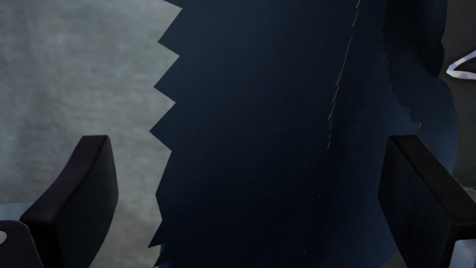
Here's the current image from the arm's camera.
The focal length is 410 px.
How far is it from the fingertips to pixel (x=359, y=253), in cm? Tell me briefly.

Approximately 7.0 centimetres.

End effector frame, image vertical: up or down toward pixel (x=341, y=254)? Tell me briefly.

Down.

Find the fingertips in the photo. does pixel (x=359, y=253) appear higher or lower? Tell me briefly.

In the photo, pixel (x=359, y=253) appears lower than the fingertips.

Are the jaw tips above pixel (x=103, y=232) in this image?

Yes.

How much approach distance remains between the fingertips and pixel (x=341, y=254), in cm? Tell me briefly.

About 1.1 centimetres.

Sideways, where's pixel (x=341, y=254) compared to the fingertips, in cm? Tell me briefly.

I'd say 3.5 centimetres to the right.

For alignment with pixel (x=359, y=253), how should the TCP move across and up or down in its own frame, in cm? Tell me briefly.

Go 4.4 centimetres to the right and 5.3 centimetres down.

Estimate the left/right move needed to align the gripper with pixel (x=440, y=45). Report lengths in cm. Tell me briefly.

My estimate is 12.9 centimetres to the right.

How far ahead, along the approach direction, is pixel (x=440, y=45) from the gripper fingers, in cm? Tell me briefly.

Estimated 16.1 centimetres.

